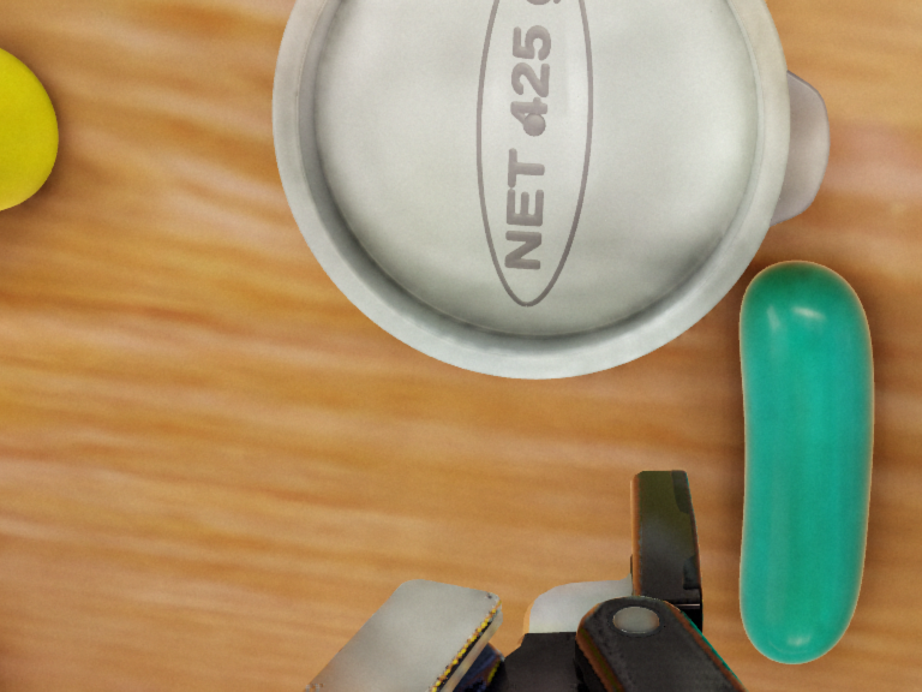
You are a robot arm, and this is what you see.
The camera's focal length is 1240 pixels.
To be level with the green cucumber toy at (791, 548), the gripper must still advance 3.8 centimeters.
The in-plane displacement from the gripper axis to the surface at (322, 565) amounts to 9.0 centimeters to the left and 3.9 centimeters down.
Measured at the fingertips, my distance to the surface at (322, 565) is 11.5 centimeters.
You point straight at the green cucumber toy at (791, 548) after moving 0.3 centimeters to the left and 2.2 centimeters down.
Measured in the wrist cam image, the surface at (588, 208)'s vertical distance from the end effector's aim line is 4.1 centimeters up.
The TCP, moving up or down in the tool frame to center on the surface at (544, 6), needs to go 6.7 centimeters up.
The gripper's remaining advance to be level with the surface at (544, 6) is 1.2 centimeters.
